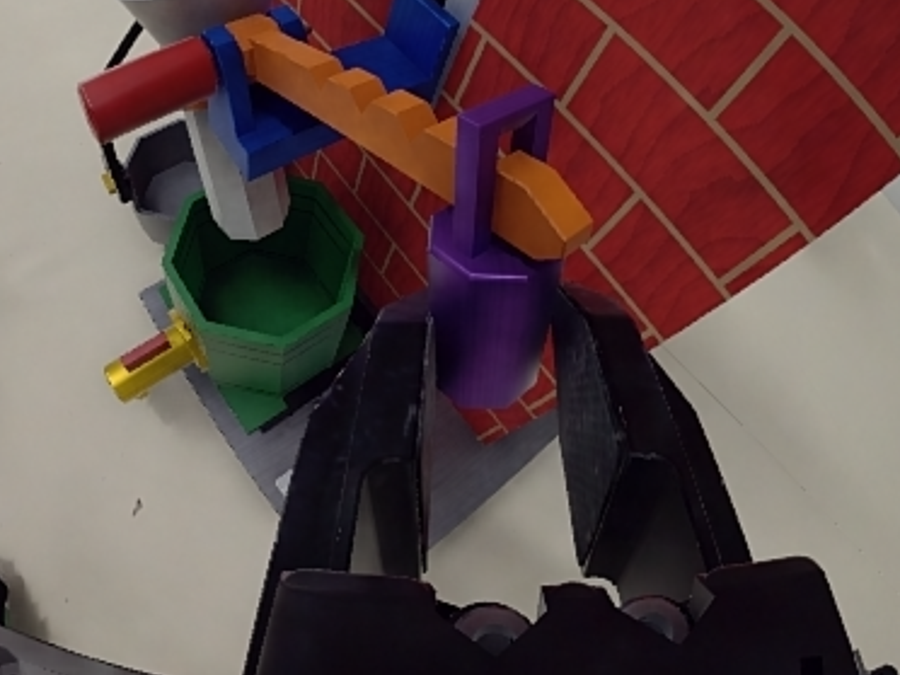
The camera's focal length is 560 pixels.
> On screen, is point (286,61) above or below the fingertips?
above
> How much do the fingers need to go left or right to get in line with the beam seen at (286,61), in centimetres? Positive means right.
-3.7
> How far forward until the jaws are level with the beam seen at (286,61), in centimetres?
1.1
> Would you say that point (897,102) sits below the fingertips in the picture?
no
